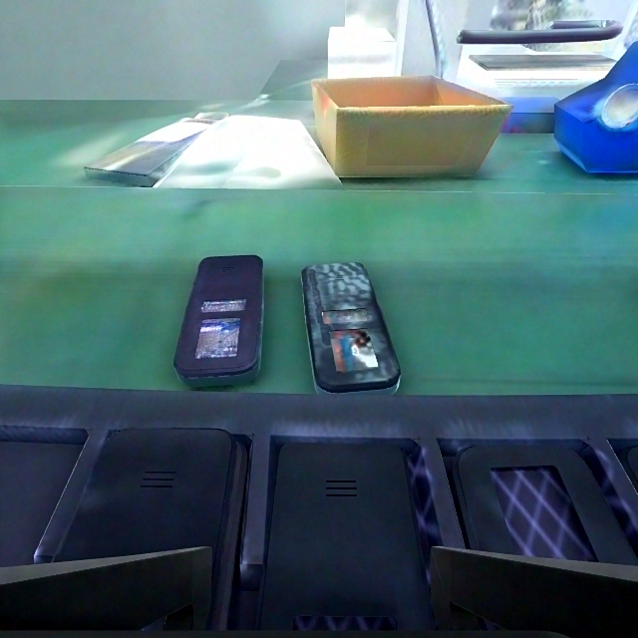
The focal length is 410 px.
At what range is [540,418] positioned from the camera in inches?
5.72

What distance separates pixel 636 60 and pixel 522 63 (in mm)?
378

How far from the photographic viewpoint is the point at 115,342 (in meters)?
0.26

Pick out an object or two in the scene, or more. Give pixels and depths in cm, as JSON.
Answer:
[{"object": "black back cover", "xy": [310, 569], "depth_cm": 11.7}, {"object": "dark back cover", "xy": [580, 490], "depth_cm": 13.1}, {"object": "tan box", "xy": [443, 142], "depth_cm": 45.6}, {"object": "dark phone", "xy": [337, 363], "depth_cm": 22.3}]

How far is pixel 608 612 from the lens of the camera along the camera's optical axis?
0.139ft

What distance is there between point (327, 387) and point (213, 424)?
0.244ft

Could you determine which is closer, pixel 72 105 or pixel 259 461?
pixel 259 461

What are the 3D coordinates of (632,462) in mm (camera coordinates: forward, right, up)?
(136, 105, -48)

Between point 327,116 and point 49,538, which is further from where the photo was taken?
point 327,116

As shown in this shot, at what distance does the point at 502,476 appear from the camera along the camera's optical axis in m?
0.14

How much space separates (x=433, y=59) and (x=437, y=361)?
2.156 feet

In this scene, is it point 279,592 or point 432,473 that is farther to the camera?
point 432,473

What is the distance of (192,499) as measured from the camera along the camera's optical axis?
0.13m

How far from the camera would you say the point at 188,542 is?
0.384 feet

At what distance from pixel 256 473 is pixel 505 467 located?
84mm

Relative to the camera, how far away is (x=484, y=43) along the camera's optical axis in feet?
1.96

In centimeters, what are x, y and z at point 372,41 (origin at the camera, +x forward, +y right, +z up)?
(71.7, 9.4, 49.2)

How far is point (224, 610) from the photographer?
4.35 inches
